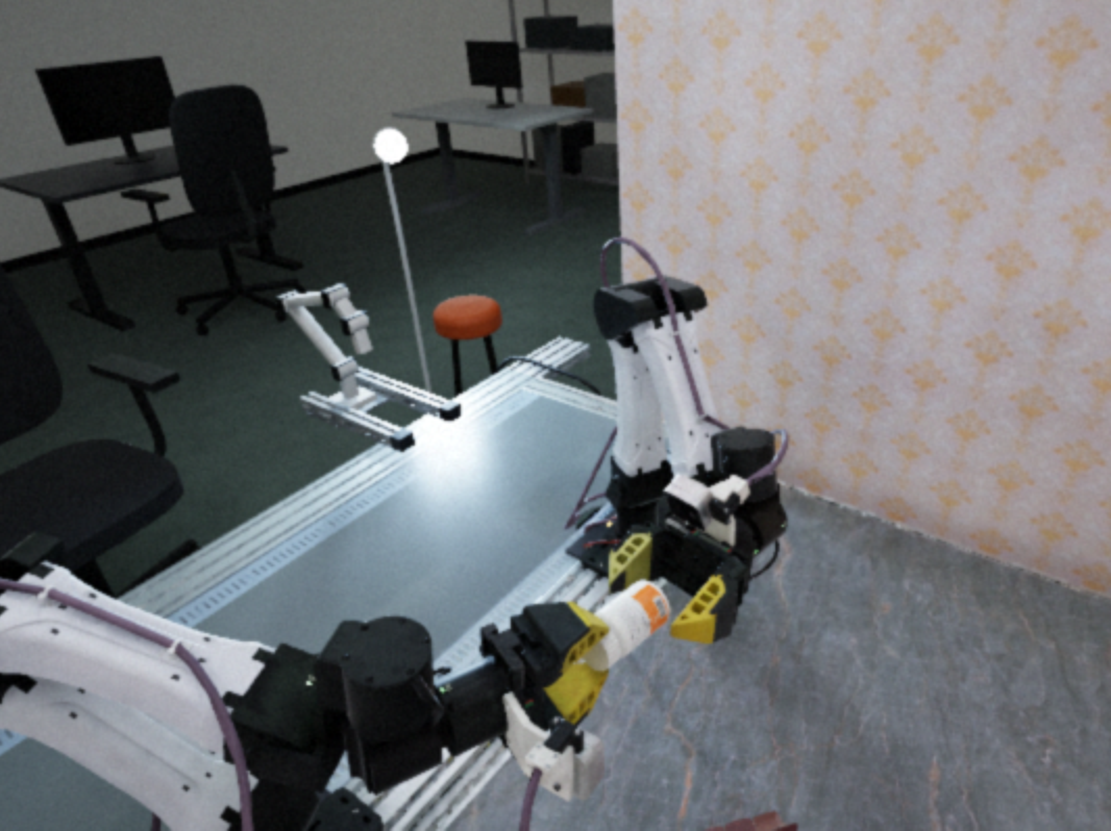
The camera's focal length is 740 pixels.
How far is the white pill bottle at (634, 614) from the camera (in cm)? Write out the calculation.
Actual span ≈ 4.3 cm
Endpoints: (619, 593), (649, 634)
Apparent span = √((649 - 619)² + (634 - 593)²) = 51 px
Distance = focal length · actual span / apparent span = 740 · 4.3 / 51 = 62.4 cm
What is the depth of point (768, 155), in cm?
106.9
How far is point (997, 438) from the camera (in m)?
1.061
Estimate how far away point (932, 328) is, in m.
1.044
